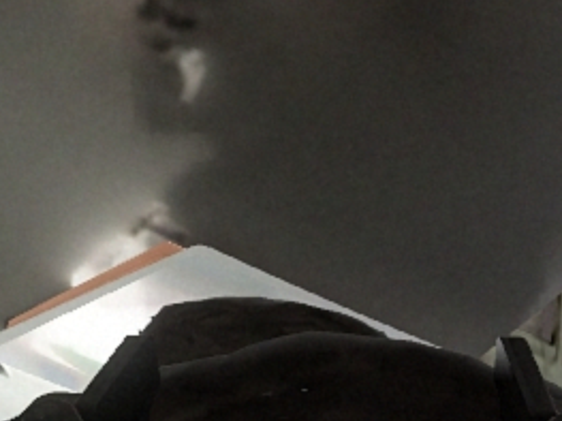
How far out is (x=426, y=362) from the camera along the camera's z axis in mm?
140

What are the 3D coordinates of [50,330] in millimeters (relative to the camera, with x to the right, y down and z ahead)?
(-156, 79, 388)

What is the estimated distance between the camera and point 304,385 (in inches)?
5.37

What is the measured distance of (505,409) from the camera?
12.9 centimetres

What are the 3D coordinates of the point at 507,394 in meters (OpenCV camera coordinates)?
(0.050, 0.042, 0.127)

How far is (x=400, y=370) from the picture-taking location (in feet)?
0.45

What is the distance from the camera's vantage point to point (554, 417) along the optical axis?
3.99 inches

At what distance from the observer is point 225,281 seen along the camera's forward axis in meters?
0.33

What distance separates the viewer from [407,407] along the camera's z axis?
13.2cm

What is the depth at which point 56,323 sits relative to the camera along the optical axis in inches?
15.01

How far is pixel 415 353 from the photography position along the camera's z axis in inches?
5.55
